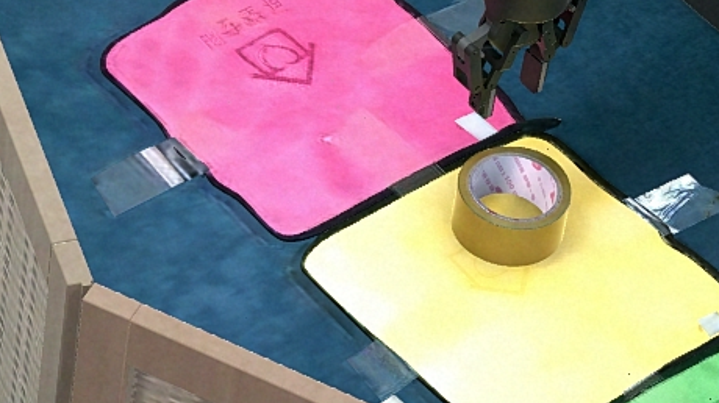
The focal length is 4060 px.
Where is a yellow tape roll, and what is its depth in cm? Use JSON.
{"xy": [519, 238], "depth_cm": 352.9}
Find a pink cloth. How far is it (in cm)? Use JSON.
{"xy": [325, 116], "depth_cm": 366.0}
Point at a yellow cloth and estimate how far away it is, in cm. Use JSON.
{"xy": [607, 335], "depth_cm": 351.4}
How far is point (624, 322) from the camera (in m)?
3.526
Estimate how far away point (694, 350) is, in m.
3.511
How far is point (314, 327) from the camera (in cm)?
348.5
